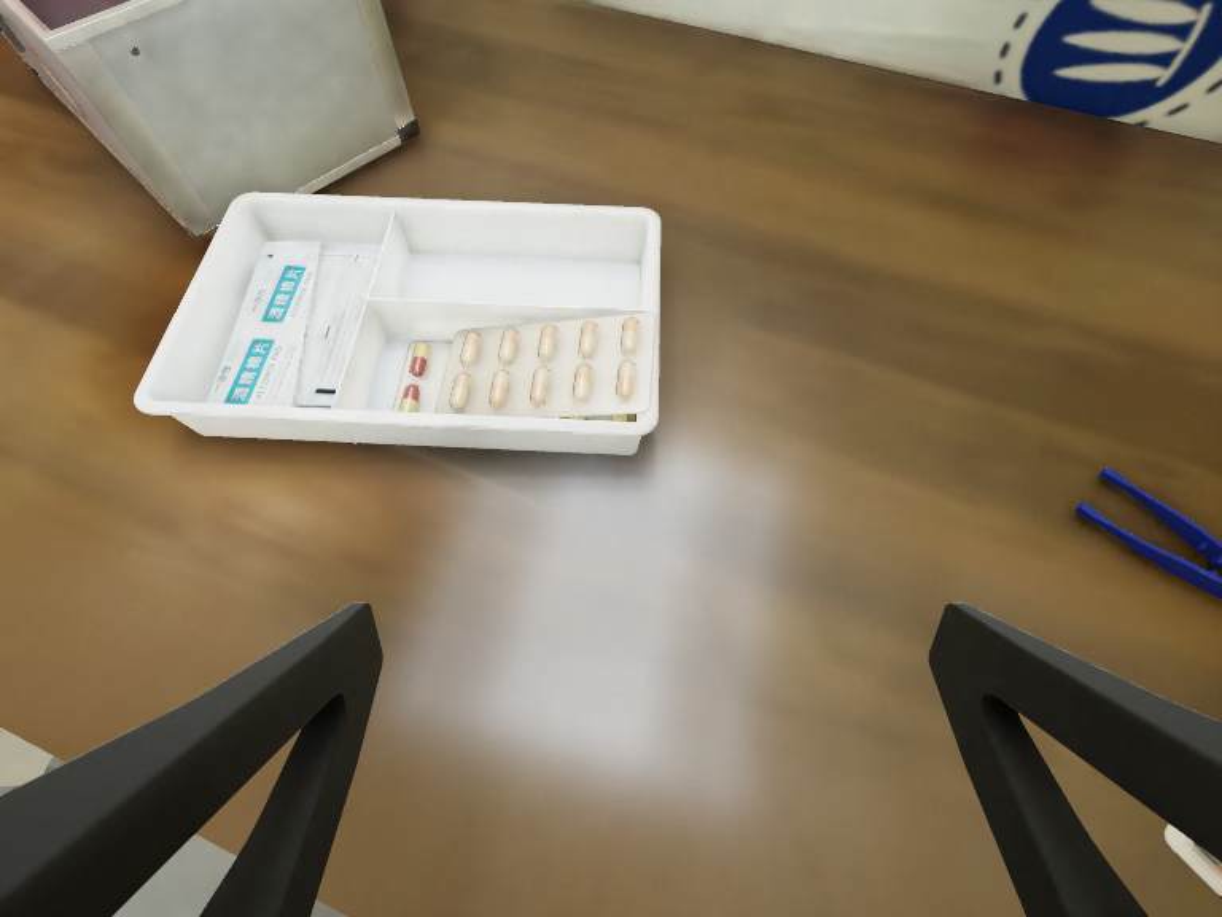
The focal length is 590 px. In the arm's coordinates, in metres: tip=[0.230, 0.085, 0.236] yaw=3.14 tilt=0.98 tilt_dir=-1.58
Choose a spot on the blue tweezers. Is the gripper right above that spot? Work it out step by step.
Blue tweezers: pixel (1190, 572)
Spot straight below the gripper: (628, 707)
Error right in the picture ≈ 0.250 m
Error up in the picture ≈ 0.053 m
Picture right, in the arm's axes = (cos(yaw), sin(yaw)) = (cos(3.14), sin(3.14)) = (-1.000, 0.002)
Picture up, in the arm's axes = (-sin(yaw), cos(yaw)) = (-0.002, -1.000)
Move = error right · picture right + error up · picture up = 0.250 · (-1.000, 0.002) + 0.053 · (-0.002, -1.000) = (-0.250, -0.052) m
Goal = tip + move = (0.230, 0.085) + (-0.250, -0.052) = (-0.020, 0.033) m
Distance to move = √((-0.250)² + (-0.052)²) = 0.255 m
Lined up (within 0.02 m)? 0.255 ≥ 0.02, so no
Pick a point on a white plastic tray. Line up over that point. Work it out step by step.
White plastic tray: pixel (578, 252)
Spot straight below the gripper: (628, 707)
Error right in the picture ≈ -0.025 m
Error up in the picture ≈ 0.247 m
Picture right, in the arm's axes = (cos(yaw), sin(yaw)) = (cos(3.14), sin(3.14)) = (-1.000, 0.002)
Picture up, in the arm's axes = (-sin(yaw), cos(yaw)) = (-0.002, -1.000)
Move = error right · picture right + error up · picture up = -0.025 · (-1.000, 0.002) + 0.247 · (-0.002, -1.000) = (0.025, -0.247) m
Goal = tip + move = (0.230, 0.085) + (0.025, -0.247) = (0.255, -0.162) m
Distance to move = √(0.025² + (-0.247)²) = 0.248 m
Already lined up (within 0.02 m)? 0.248 ≥ 0.02, so no
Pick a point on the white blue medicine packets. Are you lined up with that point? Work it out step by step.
White blue medicine packets: pixel (268, 358)
Spot straight below the gripper: (628, 707)
Error right in the picture ≈ -0.183 m
Error up in the picture ≈ 0.166 m
Picture right, in the arm's axes = (cos(yaw), sin(yaw)) = (cos(3.14), sin(3.14)) = (-1.000, 0.002)
Picture up, in the arm's axes = (-sin(yaw), cos(yaw)) = (-0.002, -1.000)
Move = error right · picture right + error up · picture up = -0.183 · (-1.000, 0.002) + 0.166 · (-0.002, -1.000) = (0.183, -0.166) m
Goal = tip + move = (0.230, 0.085) + (0.183, -0.166) = (0.413, -0.081) m
Distance to move = √(0.183² + (-0.166)²) = 0.247 m
Lined up (within 0.02 m)? 0.247 ≥ 0.02, so no
